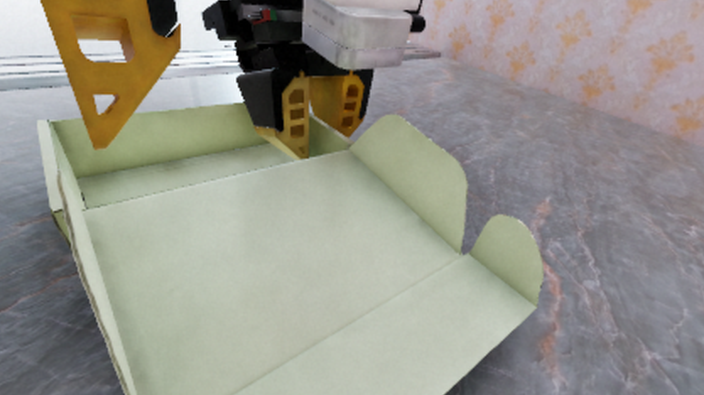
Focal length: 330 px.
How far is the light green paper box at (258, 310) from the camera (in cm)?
11.8
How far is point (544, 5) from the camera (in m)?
0.566
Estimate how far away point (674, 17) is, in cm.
46.1
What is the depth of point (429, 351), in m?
0.122
